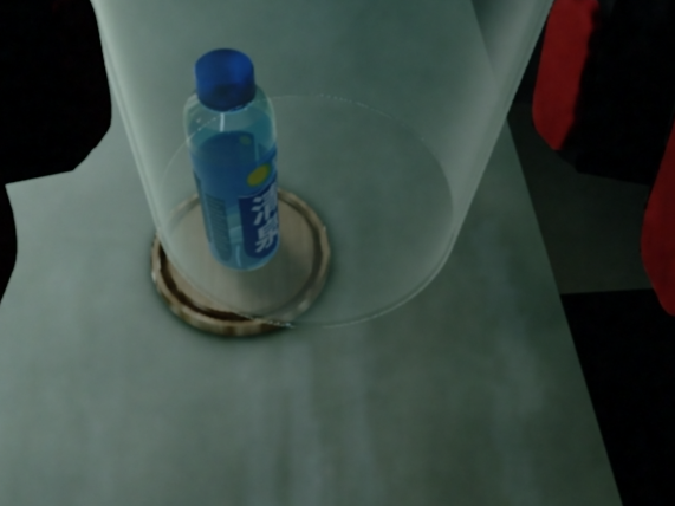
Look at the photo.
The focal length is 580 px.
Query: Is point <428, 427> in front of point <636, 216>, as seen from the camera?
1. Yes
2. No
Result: 1. Yes
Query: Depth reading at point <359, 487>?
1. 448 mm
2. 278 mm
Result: 1. 448 mm
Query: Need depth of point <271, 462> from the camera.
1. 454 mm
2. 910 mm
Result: 1. 454 mm
